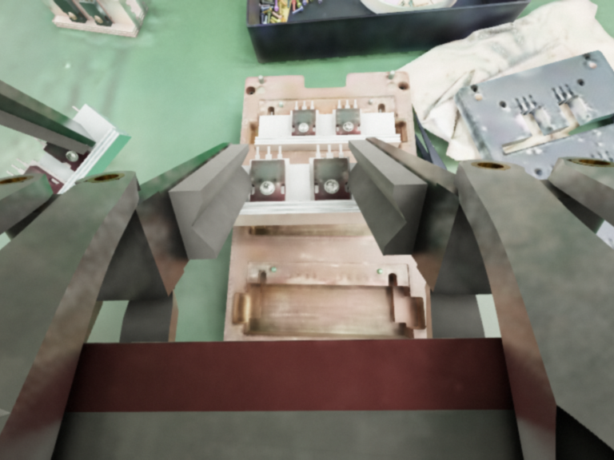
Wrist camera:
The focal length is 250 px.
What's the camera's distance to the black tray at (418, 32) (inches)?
8.4 inches or so.
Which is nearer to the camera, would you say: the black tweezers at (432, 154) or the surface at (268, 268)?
The surface at (268, 268) is nearer.
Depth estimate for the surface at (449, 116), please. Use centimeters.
The depth is 20.9 centimeters.
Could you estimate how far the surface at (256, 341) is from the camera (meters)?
Approximately 0.020 meters.
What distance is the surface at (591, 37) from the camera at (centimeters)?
Close to 22.6 centimeters.
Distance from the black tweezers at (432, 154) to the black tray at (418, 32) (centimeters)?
Close to 10.9 centimeters.
